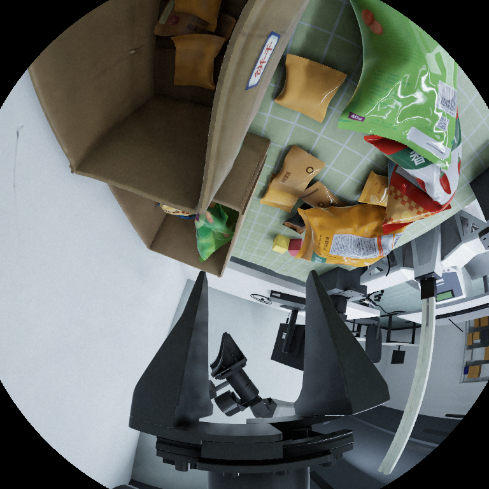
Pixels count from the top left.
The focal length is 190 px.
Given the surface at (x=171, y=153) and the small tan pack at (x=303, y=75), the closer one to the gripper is the surface at (x=171, y=153).
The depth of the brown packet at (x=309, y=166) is 268 millimetres.
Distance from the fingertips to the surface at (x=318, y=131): 236 millimetres.
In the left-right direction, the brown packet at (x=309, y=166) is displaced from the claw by 92 millimetres to the right.
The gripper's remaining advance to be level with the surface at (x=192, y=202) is 85 millimetres.
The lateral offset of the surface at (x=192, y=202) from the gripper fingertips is 56 millimetres to the left.
